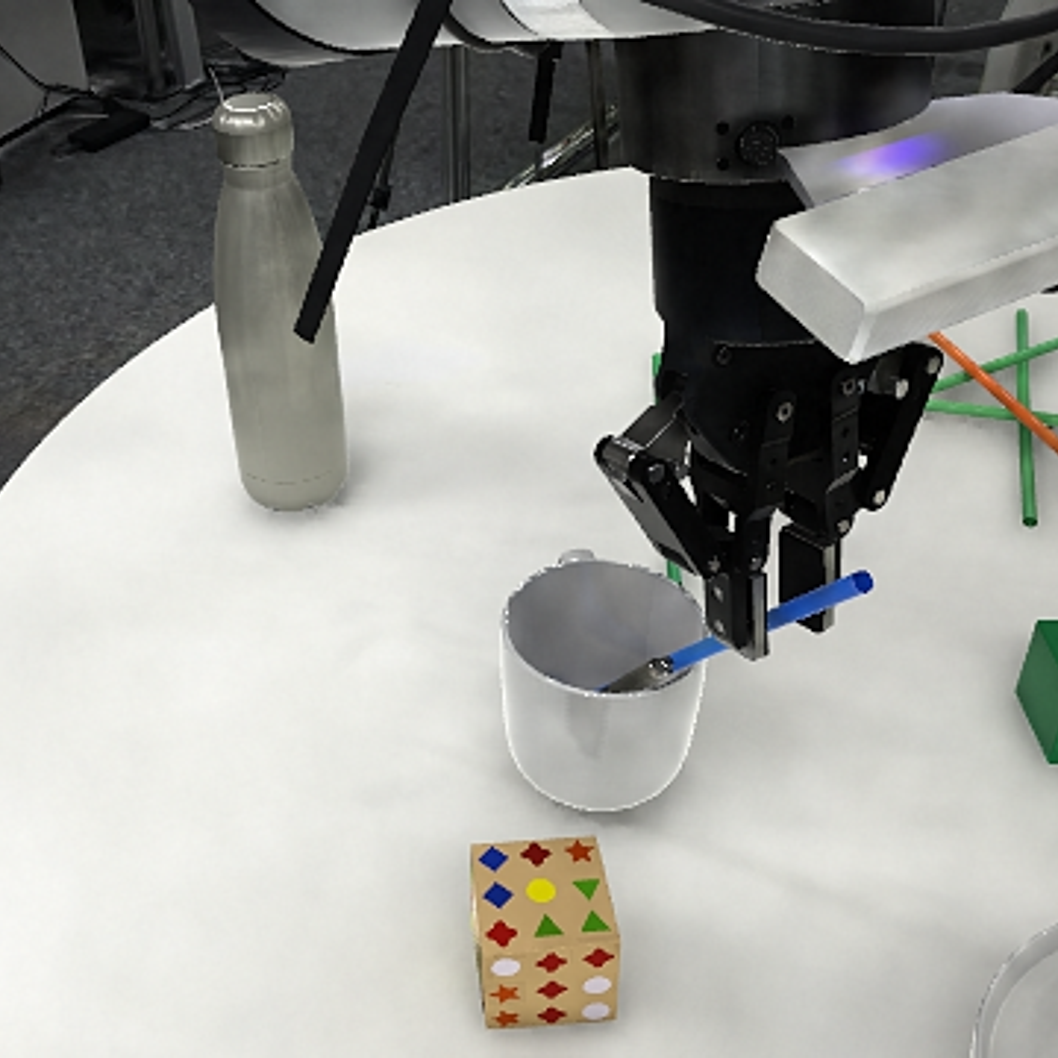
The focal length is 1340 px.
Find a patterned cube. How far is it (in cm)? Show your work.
Position in the image: (551, 956)
Edges: (538, 840), (552, 1025)
Span in the image = √((552 − 538)² + (1025 − 840)²) = 186 px
True span ≈ 7.4 cm
Distance from the camera = focal length × true span / span in the image = 1340 × 7.4 / 186 = 53.3 cm
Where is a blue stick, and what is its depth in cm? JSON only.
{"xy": [839, 592], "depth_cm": 44.9}
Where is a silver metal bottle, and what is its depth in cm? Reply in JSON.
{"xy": [265, 301], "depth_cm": 74.9}
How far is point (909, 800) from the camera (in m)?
0.627
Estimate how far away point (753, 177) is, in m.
0.373
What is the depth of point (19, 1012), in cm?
57.7
